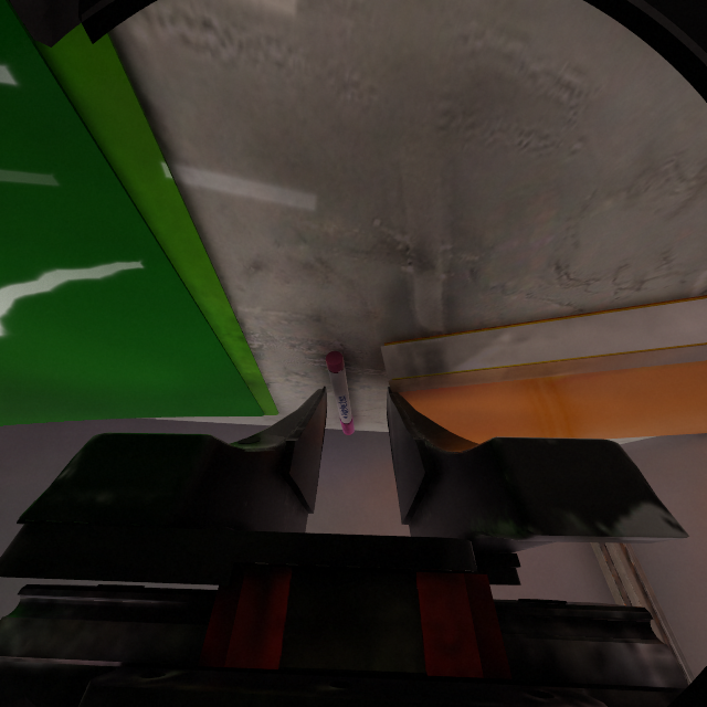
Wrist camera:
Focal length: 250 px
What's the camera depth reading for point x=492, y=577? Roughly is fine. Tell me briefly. Point x=492, y=577 sits about 7 cm away.
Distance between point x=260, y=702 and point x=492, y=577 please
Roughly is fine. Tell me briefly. About 7 cm, straight-line.
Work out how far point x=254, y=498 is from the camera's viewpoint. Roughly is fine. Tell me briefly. Approximately 6 cm.
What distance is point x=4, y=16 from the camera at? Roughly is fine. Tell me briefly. Close to 4 cm.
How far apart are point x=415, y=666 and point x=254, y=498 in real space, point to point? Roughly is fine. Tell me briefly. roughly 4 cm
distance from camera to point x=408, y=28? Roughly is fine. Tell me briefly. The depth is 5 cm.
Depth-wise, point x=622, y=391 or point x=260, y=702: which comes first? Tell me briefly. Point x=260, y=702.
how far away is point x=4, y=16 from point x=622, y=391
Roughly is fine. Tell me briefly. Close to 26 cm.
